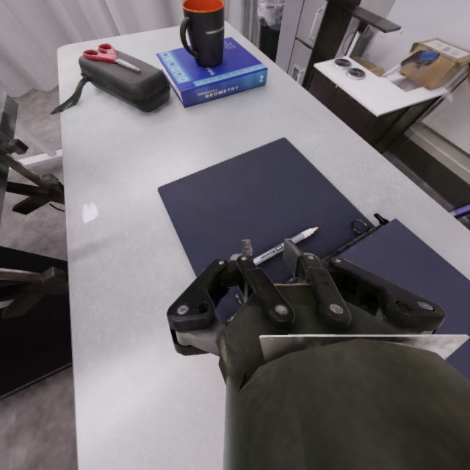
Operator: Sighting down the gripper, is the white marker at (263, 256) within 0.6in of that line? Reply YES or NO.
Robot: NO
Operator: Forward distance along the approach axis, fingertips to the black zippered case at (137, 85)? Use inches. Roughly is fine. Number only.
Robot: 10
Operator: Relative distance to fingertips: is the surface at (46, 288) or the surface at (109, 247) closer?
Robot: surface at (109, 247)
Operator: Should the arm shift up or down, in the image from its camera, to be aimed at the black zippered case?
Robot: up
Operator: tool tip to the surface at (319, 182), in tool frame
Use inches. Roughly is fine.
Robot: 5 right, 2 up, 6 forward
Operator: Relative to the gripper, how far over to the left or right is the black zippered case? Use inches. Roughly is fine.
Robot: 10 left
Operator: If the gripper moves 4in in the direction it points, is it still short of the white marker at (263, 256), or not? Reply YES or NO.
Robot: NO
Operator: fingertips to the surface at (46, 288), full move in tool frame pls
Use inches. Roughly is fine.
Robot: 12 left, 3 down, 1 forward
